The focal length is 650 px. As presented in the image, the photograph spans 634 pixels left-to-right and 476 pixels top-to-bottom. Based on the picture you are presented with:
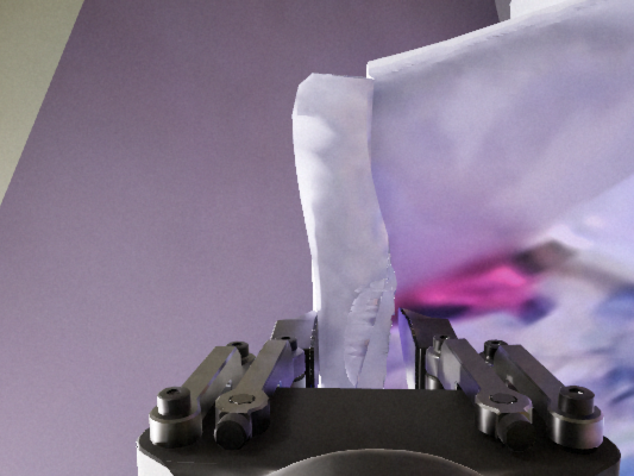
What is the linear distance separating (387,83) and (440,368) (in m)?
0.108

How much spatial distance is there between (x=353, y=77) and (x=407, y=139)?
3.0 cm

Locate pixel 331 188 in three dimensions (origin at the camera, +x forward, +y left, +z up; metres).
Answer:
(0.212, -0.005, 0.016)

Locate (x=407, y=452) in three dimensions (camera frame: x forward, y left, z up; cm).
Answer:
(9.8, -1.4, -3.3)

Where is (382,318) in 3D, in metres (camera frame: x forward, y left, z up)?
(0.211, -0.021, -0.026)

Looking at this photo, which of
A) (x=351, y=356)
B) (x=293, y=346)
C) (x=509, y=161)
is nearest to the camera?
(x=293, y=346)

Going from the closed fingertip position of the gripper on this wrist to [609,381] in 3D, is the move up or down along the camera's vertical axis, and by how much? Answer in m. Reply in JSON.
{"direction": "down", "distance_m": 0.036}

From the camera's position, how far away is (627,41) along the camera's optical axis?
213 mm

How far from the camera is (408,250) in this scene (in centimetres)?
25.7

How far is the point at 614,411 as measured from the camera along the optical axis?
29.7 centimetres

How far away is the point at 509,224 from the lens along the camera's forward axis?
25.1 centimetres

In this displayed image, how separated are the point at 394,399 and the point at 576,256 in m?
0.147

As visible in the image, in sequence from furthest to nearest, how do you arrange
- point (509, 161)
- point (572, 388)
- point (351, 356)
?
point (509, 161), point (351, 356), point (572, 388)

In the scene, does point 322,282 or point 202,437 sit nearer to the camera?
point 202,437

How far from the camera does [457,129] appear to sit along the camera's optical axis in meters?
0.234

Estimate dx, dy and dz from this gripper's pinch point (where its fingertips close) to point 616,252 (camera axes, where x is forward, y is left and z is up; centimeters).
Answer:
(1.7, -10.3, 2.3)

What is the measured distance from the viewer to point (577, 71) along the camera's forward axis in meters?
0.219

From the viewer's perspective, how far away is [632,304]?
0.894 ft

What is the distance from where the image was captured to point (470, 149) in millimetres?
237

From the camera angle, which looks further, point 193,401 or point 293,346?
point 293,346

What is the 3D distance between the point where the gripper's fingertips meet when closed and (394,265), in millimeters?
31

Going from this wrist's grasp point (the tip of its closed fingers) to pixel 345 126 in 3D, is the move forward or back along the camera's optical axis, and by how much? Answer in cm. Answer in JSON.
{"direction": "back", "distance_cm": 2.8}

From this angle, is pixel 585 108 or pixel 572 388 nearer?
pixel 572 388

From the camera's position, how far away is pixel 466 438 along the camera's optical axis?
126mm

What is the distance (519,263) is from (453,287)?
28mm

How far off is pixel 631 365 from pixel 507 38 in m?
0.164
